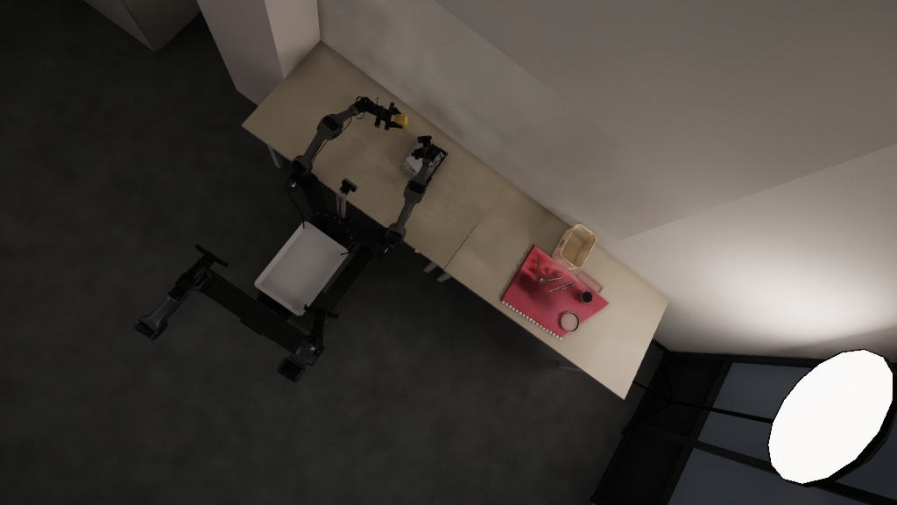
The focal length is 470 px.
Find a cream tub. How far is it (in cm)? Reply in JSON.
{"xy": [582, 241], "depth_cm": 287.0}
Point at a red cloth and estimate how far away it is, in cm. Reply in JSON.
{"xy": [539, 303], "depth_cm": 272.8}
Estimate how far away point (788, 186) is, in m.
1.671
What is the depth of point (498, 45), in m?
1.914
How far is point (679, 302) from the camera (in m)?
2.903
